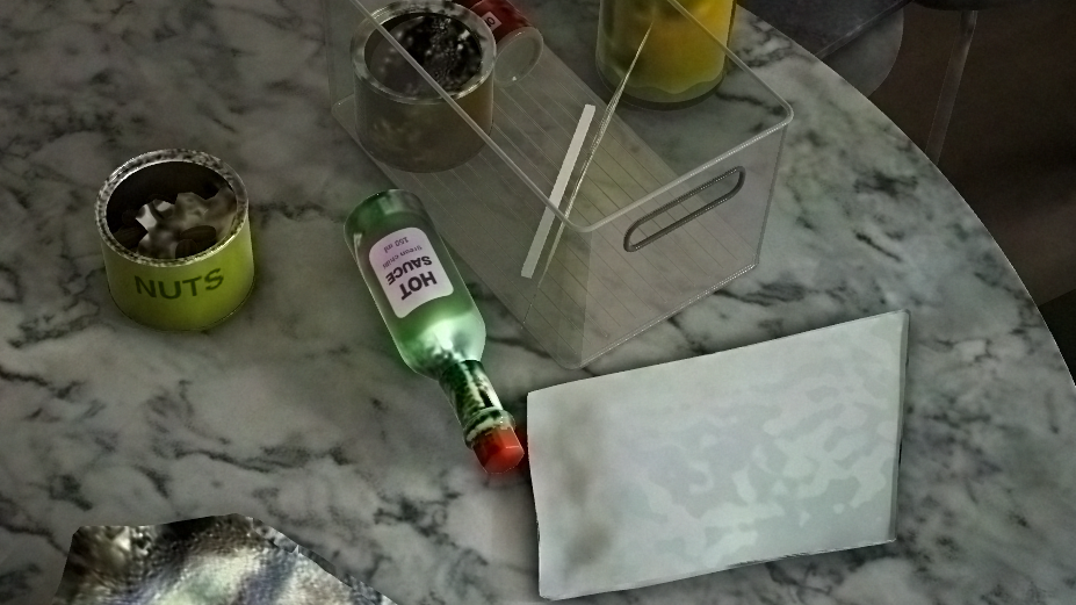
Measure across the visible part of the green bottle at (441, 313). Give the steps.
Physical size ≈ 4.8 cm
Edges: (392, 338), (472, 298)
Apparent size = √((472 - 392)² + (338 - 298)²) = 89 px
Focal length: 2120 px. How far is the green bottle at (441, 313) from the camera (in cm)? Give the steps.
Distance = focal length × physical size / apparent size = 2120 × 4.8 / 89 = 114.3 cm
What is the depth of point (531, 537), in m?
1.103
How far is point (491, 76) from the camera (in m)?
1.233
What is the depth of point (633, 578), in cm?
107.1
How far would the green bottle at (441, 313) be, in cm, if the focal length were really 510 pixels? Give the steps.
Distance = focal length × physical size / apparent size = 510 × 4.8 / 89 = 27.5 cm
